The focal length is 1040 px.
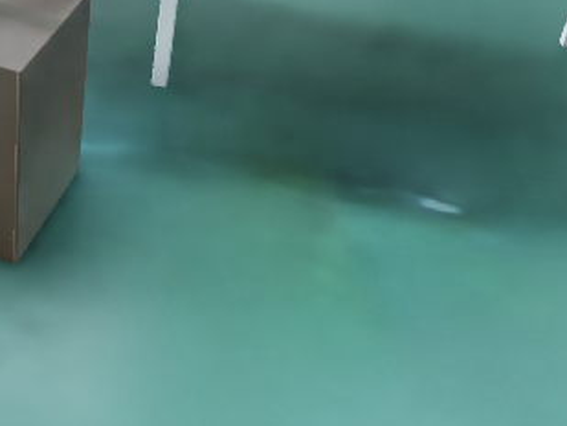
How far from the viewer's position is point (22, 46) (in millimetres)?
1977

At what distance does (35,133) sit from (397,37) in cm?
145.3

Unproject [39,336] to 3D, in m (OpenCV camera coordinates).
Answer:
(-0.479, 0.241, 2.105)

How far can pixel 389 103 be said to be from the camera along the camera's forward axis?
2.930 m

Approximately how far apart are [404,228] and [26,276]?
2.923 feet

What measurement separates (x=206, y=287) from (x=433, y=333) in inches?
19.80

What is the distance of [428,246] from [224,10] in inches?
43.35

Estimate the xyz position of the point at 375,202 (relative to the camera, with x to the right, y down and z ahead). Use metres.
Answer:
(0.228, -0.026, 2.589)

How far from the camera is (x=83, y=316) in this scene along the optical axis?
216.2 centimetres

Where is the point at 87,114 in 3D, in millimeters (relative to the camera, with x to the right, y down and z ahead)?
(-498, -251, 2662)

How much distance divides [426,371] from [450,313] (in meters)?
0.192

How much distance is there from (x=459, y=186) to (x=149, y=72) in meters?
0.894

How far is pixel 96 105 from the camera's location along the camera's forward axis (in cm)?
269.7

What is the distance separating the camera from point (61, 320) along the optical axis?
84.47 inches

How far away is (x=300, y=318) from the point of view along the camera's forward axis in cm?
225.6

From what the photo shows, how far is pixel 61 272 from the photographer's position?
2243mm

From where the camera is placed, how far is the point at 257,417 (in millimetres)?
2045

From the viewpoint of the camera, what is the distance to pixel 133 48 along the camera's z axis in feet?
9.588
